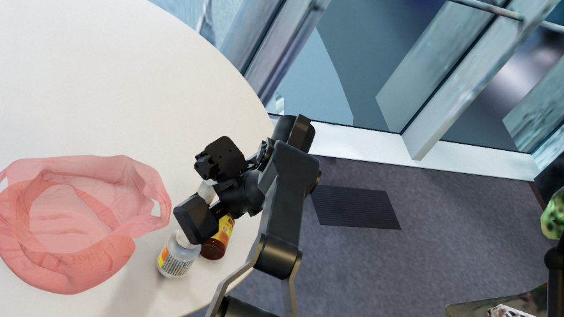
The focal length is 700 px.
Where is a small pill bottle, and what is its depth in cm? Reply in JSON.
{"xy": [176, 268], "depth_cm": 115.7}
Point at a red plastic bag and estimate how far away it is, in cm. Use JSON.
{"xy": [69, 219], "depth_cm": 115.8}
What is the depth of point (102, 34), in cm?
147.0
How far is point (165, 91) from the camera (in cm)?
145.3
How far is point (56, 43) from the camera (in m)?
1.392
